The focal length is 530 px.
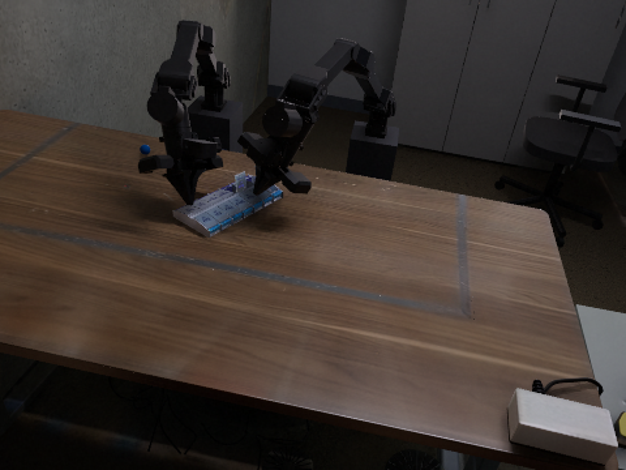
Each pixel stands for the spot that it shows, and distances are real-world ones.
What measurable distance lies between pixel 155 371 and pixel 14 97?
1.102 meters

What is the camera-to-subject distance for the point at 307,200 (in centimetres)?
123.5

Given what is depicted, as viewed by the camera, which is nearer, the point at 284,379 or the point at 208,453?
the point at 284,379

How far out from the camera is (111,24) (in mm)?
1893

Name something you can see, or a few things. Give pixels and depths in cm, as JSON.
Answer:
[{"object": "white power strip box", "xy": [530, 413], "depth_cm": 73.2}]

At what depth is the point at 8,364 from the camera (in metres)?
1.729

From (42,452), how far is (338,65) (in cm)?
139.1

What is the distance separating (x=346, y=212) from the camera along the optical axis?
1.209 metres

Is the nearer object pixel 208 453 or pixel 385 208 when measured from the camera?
pixel 385 208

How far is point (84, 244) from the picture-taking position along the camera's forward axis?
1033 millimetres

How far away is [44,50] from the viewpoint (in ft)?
5.239

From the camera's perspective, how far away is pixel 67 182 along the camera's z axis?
1.209 m

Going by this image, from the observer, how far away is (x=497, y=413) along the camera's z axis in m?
0.785

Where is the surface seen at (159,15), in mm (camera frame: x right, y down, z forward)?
(-628, -905, 2208)

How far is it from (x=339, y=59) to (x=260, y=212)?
0.371 m

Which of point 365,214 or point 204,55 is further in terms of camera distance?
point 204,55

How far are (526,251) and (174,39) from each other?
187.4cm

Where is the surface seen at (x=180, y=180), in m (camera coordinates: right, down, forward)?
(-0.270, -0.111, 1.097)
